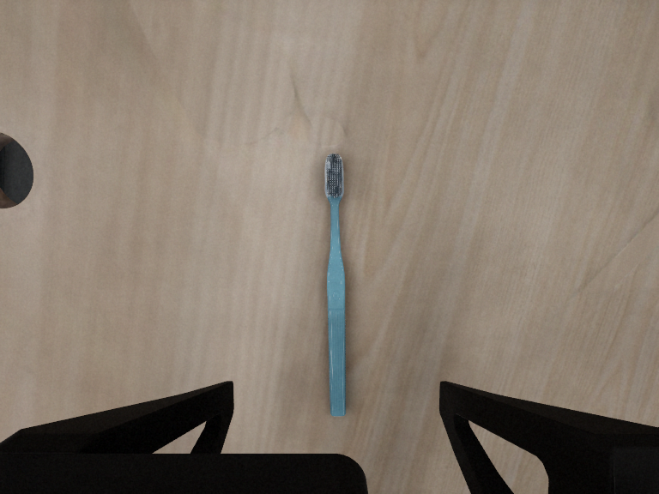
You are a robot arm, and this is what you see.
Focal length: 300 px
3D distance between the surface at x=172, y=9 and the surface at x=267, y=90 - 7.4 centimeters.
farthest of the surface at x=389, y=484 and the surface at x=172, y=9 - The surface at x=389, y=484.
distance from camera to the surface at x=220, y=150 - 19.5 centimeters.
